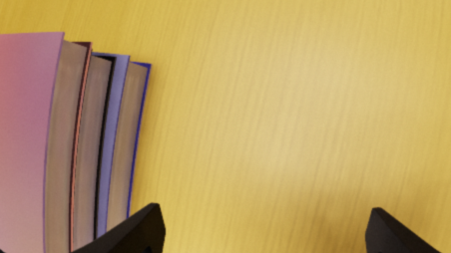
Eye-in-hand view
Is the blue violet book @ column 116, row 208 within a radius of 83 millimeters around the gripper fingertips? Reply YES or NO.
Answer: NO
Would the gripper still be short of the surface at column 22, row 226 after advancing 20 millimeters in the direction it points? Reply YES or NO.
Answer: YES
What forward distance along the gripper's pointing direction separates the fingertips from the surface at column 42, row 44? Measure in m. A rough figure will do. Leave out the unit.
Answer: 0.09
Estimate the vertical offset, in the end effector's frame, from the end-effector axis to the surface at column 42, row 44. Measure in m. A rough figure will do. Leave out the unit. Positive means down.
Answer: -0.04
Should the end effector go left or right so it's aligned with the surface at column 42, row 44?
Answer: left
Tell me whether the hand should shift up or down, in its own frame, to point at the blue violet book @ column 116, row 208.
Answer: down
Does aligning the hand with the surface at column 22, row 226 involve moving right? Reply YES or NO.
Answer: NO
